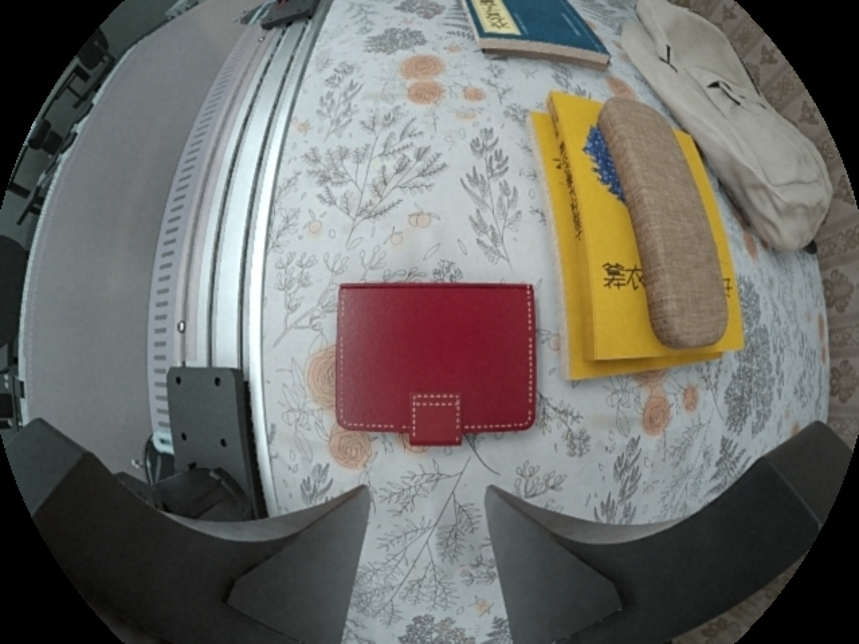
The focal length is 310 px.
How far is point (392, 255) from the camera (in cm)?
17.8
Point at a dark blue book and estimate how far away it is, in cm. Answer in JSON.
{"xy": [593, 65], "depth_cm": 19.4}
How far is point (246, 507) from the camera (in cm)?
14.3
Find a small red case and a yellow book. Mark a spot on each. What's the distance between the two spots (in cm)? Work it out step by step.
Small red case: at (454, 361), depth ≈ 15.4 cm
Yellow book: at (549, 181), depth ≈ 16.8 cm
Difference in the image plane ≈ 12.5 cm
Depth difference = 16.8 − 15.4 = 1.4 cm
Total distance = √(difference in the image plane² + depth difference²) = √(12.5² + 1.4²) = 12.6 cm
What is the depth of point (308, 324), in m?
0.17
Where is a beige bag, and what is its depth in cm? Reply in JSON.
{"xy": [694, 110], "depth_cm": 16.4}
